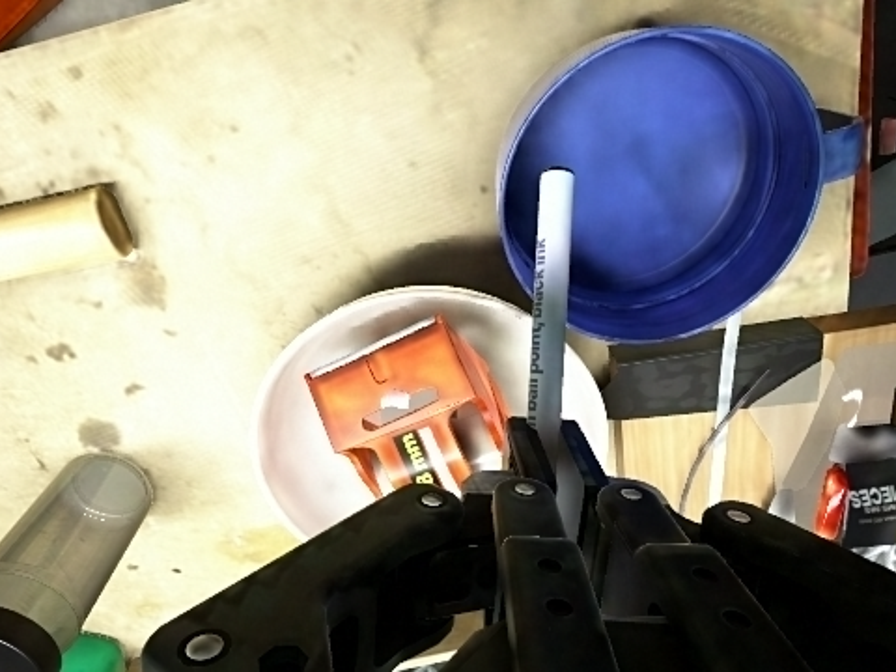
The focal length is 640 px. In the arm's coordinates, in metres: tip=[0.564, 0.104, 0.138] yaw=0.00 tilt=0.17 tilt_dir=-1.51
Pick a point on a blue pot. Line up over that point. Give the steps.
Blue pot: at (708, 122)
Spot straight below the gripper: (501, 312)
Offset right in the picture ~ 0.075 m
Offset up in the picture ~ 0.074 m
Picture right, in the arm's axes = (cos(yaw), sin(yaw)) = (cos(0.00), sin(0.00)) = (1.000, 0.000)
Picture up, in the arm's axes = (-sin(yaw), cos(yaw)) = (0.000, 1.000)
Move = offset right * picture right + offset up * picture up = 0.075 * (1.000, 0.000) + 0.074 * (0.000, 1.000) = (0.075, 0.074) m
Goal = tip + move = (0.564, 0.104) + (0.075, 0.074) = (0.639, 0.178) m
Distance to move = sqrt(0.075**2 + 0.074**2) = 0.105 m
Already lined up (within 0.02 m)? 0.105 >= 0.02, so no
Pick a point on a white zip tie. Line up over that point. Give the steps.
White zip tie: at (723, 383)
Spot straight below the gripper: (501, 312)
Offset right in the picture ~ 0.102 m
Offset up in the picture ~ -0.031 m
Picture right, in the arm's axes = (cos(yaw), sin(yaw)) = (cos(0.00), sin(0.00)) = (1.000, 0.000)
Picture up, in the arm's axes = (-sin(yaw), cos(yaw)) = (0.000, 1.000)
Move = offset right * picture right + offset up * picture up = 0.102 * (1.000, 0.000) + (-0.031) * (0.000, 1.000) = (0.102, -0.031) m
Goal = tip + move = (0.564, 0.104) + (0.102, -0.031) = (0.666, 0.073) m
Distance to move = sqrt(0.102**2 + (-0.031)**2) = 0.107 m
Already lined up (within 0.02 m)? 0.107 >= 0.02, so no
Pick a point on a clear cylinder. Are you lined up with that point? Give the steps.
Clear cylinder: at (88, 546)
Spot straight below the gripper: (501, 312)
Offset right in the picture ~ -0.165 m
Offset up in the picture ~ -0.107 m
Picture right, in the arm's axes = (cos(yaw), sin(yaw)) = (cos(0.00), sin(0.00)) = (1.000, 0.000)
Picture up, in the arm's axes = (-sin(yaw), cos(yaw)) = (0.000, 1.000)
Move = offset right * picture right + offset up * picture up = -0.165 * (1.000, 0.000) + (-0.107) * (0.000, 1.000) = (-0.165, -0.107) m
Goal = tip + move = (0.564, 0.104) + (-0.165, -0.107) = (0.399, -0.003) m
Distance to move = sqrt((-0.165)**2 + (-0.107)**2) = 0.197 m
Lined up (within 0.02 m)? 0.197 >= 0.02, so no
